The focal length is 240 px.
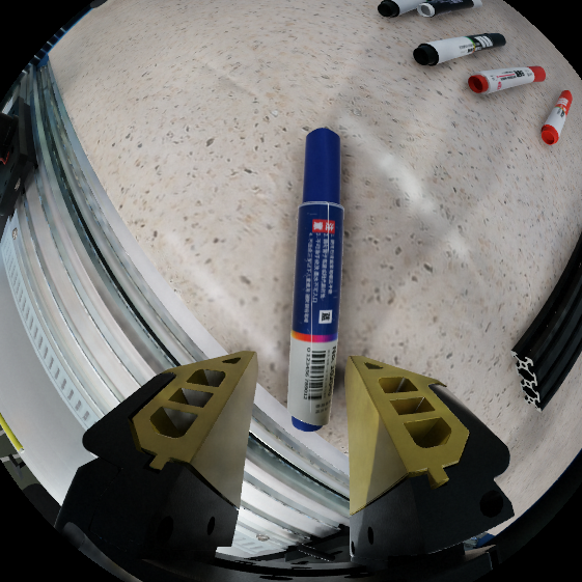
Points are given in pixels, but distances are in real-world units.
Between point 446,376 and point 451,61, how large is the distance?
20.9 centimetres

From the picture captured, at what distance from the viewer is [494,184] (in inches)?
3.62

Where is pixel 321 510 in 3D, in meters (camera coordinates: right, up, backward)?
(0.020, -0.158, -0.120)

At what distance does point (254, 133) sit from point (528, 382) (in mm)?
218

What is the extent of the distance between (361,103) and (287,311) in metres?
0.113

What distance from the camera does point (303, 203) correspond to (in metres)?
0.086

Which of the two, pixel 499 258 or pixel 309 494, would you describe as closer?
pixel 499 258

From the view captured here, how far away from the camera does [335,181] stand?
8.4cm

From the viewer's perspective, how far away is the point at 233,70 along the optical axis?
94 mm

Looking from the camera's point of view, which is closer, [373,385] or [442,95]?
[373,385]

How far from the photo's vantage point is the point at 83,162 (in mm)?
124

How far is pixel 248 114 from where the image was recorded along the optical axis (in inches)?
3.83

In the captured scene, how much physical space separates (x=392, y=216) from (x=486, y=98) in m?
0.130

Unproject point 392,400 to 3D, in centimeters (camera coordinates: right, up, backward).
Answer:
(2.7, -3.0, -5.6)

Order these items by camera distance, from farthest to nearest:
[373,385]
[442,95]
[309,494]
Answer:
[309,494], [442,95], [373,385]

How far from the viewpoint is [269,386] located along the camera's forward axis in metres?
0.110

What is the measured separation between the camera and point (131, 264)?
138mm

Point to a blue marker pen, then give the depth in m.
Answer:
(304, 406), 0.089 m

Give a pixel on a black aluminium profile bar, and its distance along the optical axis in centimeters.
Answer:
[535, 355], 8.0 centimeters
